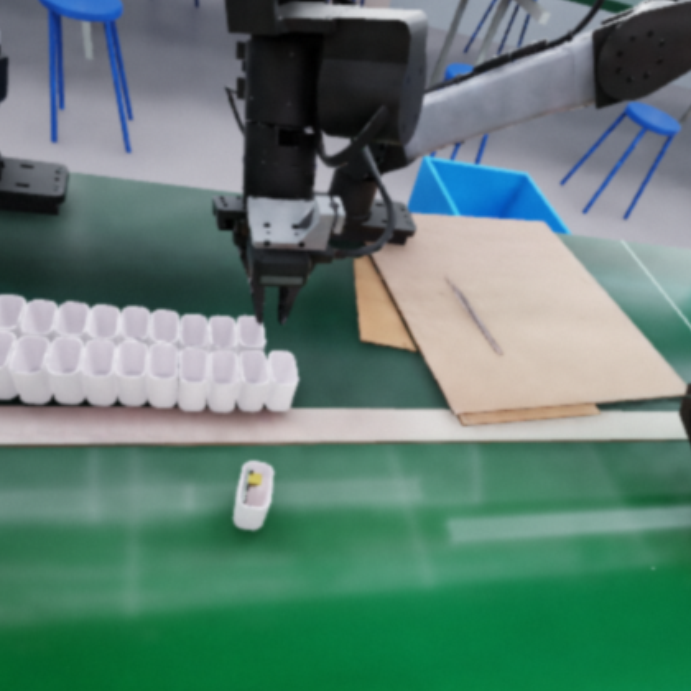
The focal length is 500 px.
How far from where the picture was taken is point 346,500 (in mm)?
462

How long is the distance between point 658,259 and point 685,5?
1.998 feet

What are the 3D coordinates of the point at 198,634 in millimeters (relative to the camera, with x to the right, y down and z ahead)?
(-113, 219, 341)

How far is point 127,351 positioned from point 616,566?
526 mm

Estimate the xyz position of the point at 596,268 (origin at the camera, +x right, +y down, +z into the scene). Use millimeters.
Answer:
(406, -112, 910)

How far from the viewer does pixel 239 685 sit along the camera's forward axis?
1.064ft

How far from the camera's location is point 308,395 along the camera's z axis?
53.5 centimetres

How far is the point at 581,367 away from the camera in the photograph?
0.694 meters

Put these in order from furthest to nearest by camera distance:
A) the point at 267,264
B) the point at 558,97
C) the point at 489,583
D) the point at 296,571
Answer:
the point at 558,97 > the point at 489,583 > the point at 296,571 > the point at 267,264

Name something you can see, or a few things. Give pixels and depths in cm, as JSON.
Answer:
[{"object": "small cardboard sheet", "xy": [369, 295], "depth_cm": 68.0}, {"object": "white plastic case", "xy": [278, 390], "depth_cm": 48.4}, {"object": "large beige sheet", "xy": [497, 267], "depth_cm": 81.1}]

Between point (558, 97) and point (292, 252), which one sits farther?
point (558, 97)

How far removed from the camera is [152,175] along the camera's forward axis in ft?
6.987

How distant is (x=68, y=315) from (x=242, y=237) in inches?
8.28

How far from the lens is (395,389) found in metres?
0.579

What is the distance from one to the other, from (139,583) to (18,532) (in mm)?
103

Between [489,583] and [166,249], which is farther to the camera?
[166,249]

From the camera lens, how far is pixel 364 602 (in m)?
0.396

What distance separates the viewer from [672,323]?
0.856 metres
